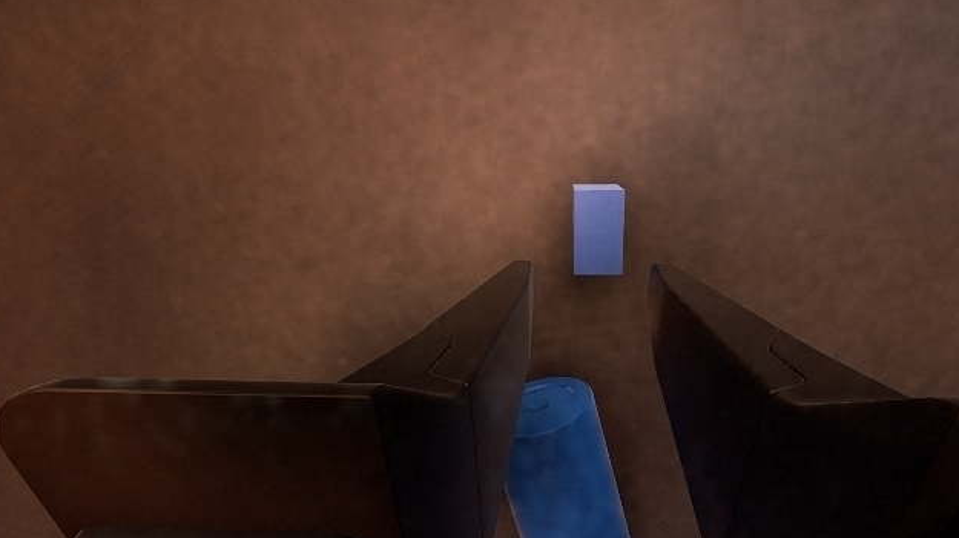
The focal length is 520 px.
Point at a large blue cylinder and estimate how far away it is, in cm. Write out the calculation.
Pixel: (563, 517)
Edges: (509, 505), (615, 478)
Apparent size = √((615 - 509)² + (505 - 478)²) = 109 px
Real size ≈ 3.2 cm
Distance from the camera = focal length · real size / apparent size = 520 · 3.2 / 109 = 15.3 cm
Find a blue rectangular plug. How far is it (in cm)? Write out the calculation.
Pixel: (594, 249)
Edges: (598, 183), (598, 274)
Apparent size = 274 - 183 = 91 px
Real size ≈ 2.3 cm
Distance from the camera = focal length · real size / apparent size = 520 · 2.3 / 91 = 13.1 cm
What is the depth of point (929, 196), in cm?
15.0
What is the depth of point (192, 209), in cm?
15.5
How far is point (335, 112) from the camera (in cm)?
14.7
